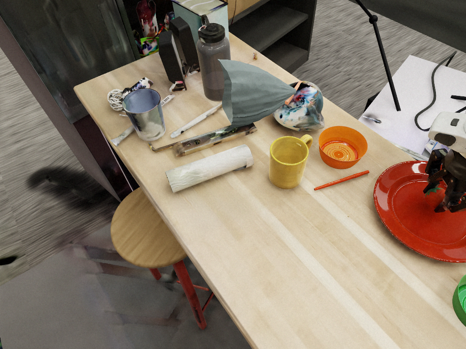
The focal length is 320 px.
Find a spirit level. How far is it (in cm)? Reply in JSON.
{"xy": [220, 135], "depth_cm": 87.4}
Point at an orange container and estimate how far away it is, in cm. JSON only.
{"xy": [344, 155], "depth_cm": 83.0}
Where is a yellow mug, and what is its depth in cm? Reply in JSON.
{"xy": [295, 157], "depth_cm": 78.8}
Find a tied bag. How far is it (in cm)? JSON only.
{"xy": [241, 94], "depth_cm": 73.9}
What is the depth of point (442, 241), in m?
0.678
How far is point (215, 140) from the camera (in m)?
0.864
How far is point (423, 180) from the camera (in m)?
0.771
